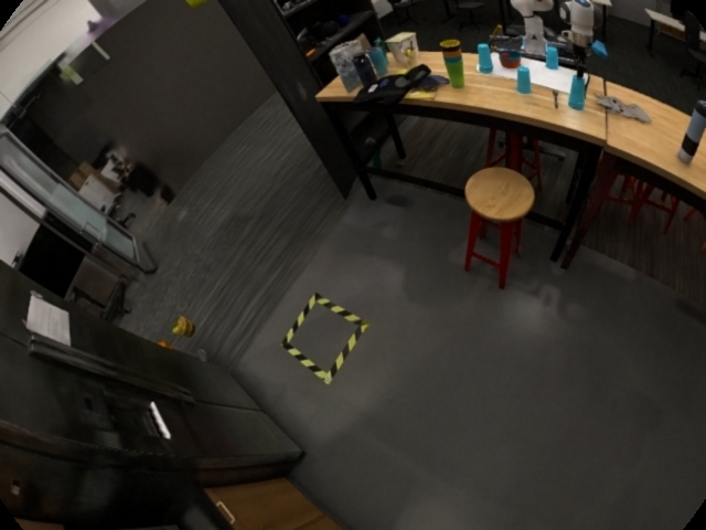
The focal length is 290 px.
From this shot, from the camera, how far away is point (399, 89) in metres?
1.202

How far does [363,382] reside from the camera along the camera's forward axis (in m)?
1.685

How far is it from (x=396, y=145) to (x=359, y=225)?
2.650 ft

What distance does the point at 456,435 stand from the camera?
1.335 metres

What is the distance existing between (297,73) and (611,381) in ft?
8.916

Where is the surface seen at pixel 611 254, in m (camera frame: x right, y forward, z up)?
(1.724, 1.404, 0.070)

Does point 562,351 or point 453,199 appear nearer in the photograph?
point 562,351

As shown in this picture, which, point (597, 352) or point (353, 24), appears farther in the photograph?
point (353, 24)

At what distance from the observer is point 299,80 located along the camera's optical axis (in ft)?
5.462

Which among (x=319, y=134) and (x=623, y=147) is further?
(x=319, y=134)

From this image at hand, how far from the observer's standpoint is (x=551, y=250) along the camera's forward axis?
1611 millimetres

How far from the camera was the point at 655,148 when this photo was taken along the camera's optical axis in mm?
627

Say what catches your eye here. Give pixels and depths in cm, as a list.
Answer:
- stool [515,163]: 153.3 cm

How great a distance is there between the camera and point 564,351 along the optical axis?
1.305m

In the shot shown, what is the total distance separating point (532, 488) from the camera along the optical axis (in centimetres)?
101.1

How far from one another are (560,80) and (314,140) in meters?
1.602

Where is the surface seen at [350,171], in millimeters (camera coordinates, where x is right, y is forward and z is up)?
(-24, 2408, 797)

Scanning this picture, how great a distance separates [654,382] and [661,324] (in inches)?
14.75
